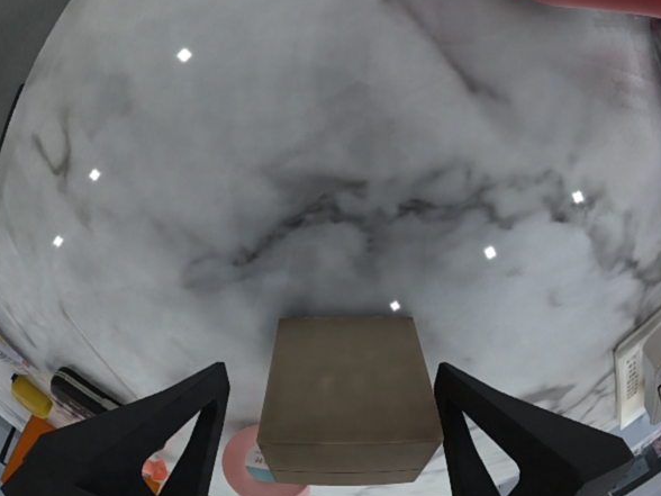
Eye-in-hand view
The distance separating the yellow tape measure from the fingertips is 31.0cm.
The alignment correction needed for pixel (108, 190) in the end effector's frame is 8.4cm left and 7.2cm up.
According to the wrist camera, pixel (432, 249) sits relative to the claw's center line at 4.7cm up.
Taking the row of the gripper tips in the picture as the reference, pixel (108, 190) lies above it.
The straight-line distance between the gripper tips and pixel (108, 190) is 11.1cm.
